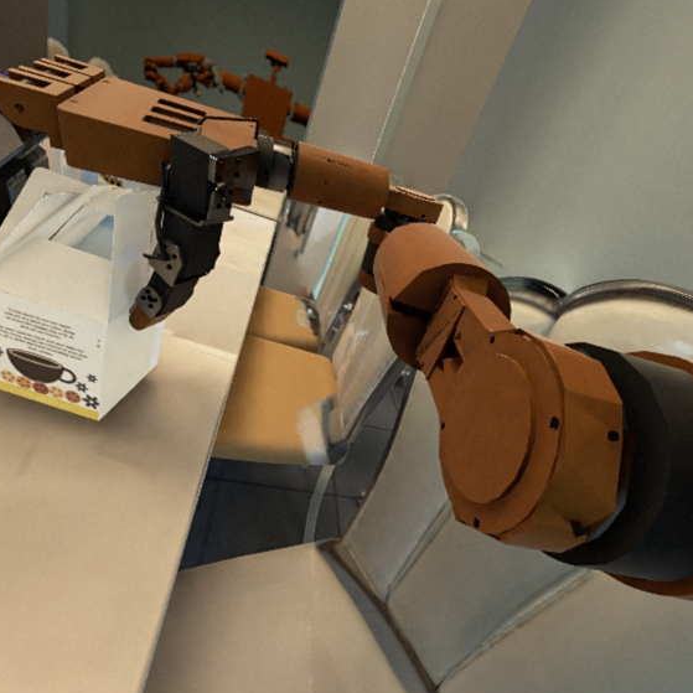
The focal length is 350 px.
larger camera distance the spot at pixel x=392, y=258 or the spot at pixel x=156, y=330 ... the spot at pixel x=156, y=330
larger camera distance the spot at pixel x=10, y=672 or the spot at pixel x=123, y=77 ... the spot at pixel x=123, y=77
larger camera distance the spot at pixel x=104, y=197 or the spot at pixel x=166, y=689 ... the spot at pixel x=166, y=689
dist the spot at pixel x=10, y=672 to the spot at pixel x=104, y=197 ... 30.6 centimeters
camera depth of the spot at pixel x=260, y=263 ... 88.0 centimeters
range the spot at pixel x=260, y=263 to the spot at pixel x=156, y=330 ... 54.5 centimeters
